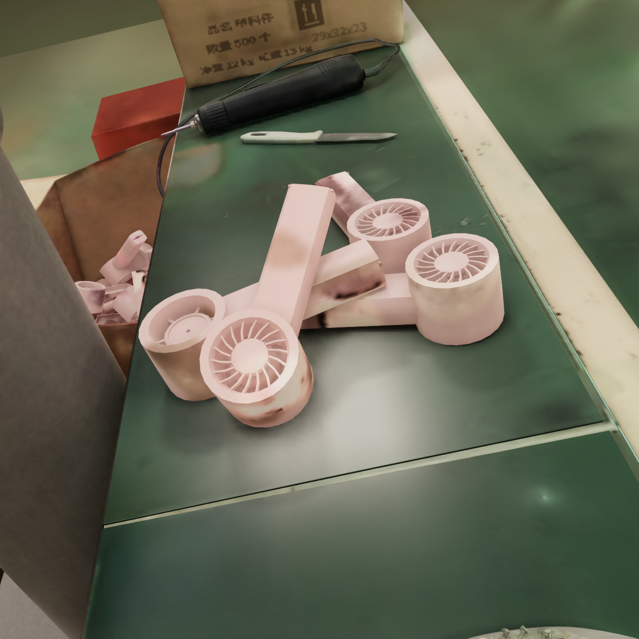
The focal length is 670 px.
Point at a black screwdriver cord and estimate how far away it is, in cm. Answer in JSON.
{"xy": [379, 68], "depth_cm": 79.3}
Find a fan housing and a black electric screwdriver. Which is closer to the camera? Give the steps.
Fan housing: pixel (261, 380), depth ≈ 39.3 cm
Black electric screwdriver: pixel (339, 82), depth ≈ 77.6 cm
Depths: 39.3 < 77.6
Answer: fan housing
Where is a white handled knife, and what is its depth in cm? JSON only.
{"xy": [299, 140], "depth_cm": 71.8}
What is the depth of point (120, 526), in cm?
38.2
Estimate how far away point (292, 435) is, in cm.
41.0
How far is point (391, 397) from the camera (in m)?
0.418
